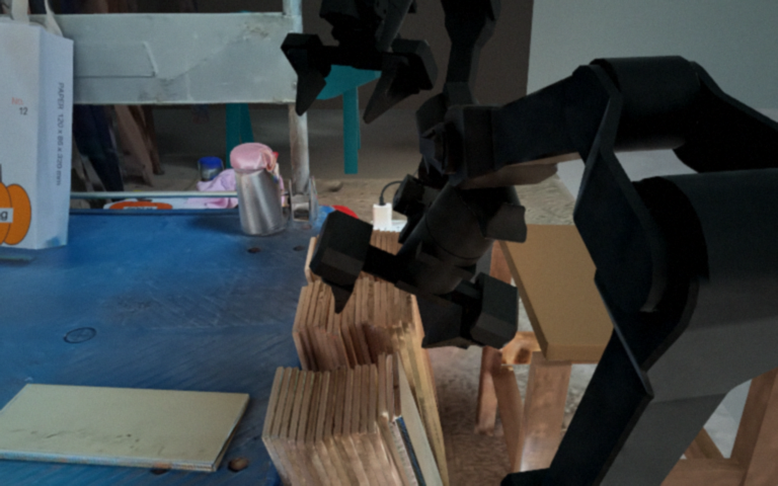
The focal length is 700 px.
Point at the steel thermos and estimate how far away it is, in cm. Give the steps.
Location: (266, 218)
Edges: (238, 202), (281, 197)
Size in the image = sqrt((281 - 238)^2 + (202 - 197)^2) = 43 px
Real size: about 7.1 cm
Depth = focal length * real size / size in the image = 700 * 7.1 / 43 = 115.6 cm
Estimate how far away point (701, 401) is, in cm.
28.1
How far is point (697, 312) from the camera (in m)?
0.215
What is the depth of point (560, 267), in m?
0.764
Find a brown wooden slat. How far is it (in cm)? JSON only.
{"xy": [327, 439], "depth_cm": 60.7}
